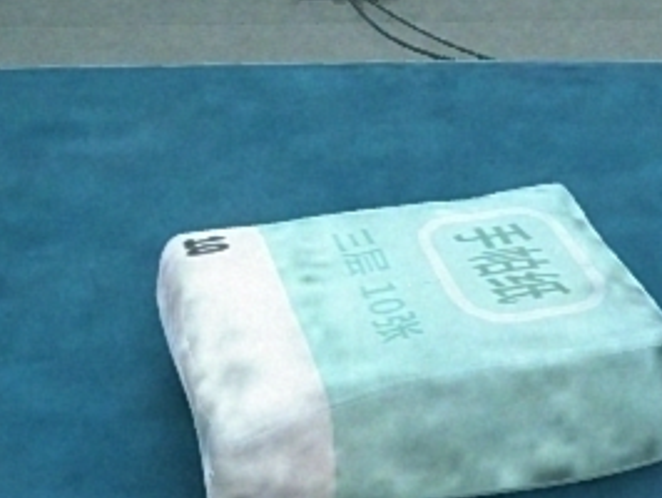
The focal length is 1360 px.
Operator: does pixel (240, 352) sit closer to the lens than pixel (41, 123) does
Reply YES or NO.
Robot: YES
Operator: Is the separation between pixel (93, 73) and the camera under 9 inches? Reply YES or NO.
Robot: NO
Operator: pixel (660, 484) further than 5 inches from cam
Reply YES or NO.
Robot: YES
Operator: Range to pixel (367, 130), in inches? Roughly is fine.
Robot: 12 inches
Operator: How far back from the lens is pixel (431, 280), in inches? Roughly is fine.
Robot: 9 inches
Operator: If I'm looking through this camera, how far away is pixel (235, 407), in inches? Roughly is fine.
Robot: 8 inches
